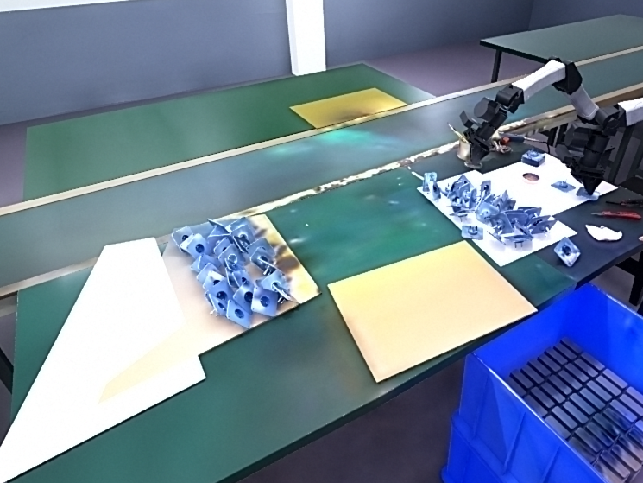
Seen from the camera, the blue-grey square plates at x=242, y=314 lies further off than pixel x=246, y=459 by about 9.7 inches.
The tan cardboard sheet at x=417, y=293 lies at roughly 44.0 inches from the camera.
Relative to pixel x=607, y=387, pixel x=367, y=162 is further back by 20.9 inches.
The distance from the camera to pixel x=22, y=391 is 38.6 inches.
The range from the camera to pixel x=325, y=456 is 61.7 inches.
